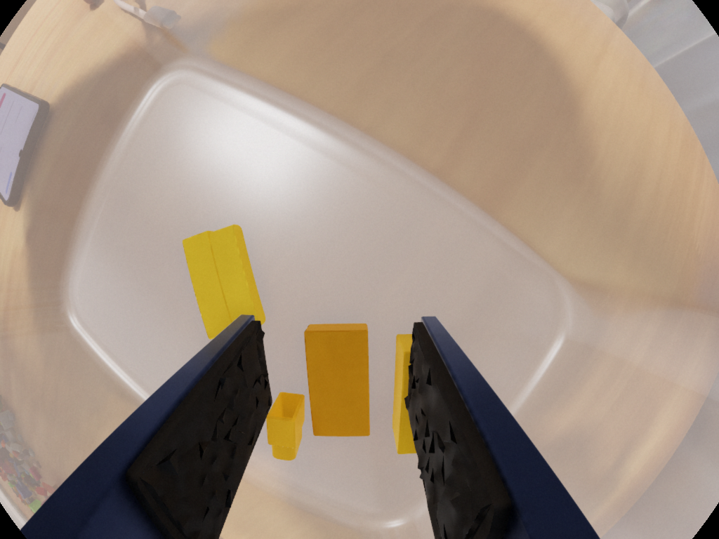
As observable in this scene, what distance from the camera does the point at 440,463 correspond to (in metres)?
0.038

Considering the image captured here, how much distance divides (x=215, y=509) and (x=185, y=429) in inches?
0.70

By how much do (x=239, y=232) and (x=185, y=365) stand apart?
0.204ft

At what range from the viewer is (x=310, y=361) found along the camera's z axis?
9.1cm

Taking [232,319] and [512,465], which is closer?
[512,465]

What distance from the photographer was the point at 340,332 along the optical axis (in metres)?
0.091

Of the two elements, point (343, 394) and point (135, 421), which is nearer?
point (135, 421)

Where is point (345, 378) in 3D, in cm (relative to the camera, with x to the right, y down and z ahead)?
(-0.4, 3.6, 9.2)

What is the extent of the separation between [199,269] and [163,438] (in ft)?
0.250

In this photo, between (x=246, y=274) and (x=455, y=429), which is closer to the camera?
(x=455, y=429)

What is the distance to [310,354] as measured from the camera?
0.299ft

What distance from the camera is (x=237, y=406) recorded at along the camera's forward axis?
1.97 inches

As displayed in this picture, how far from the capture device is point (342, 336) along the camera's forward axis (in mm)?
91

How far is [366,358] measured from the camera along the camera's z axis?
91 millimetres

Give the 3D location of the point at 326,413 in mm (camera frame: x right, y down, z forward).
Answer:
(-11, 49, 93)

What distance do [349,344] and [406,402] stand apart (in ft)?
0.090

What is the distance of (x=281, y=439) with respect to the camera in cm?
8.6
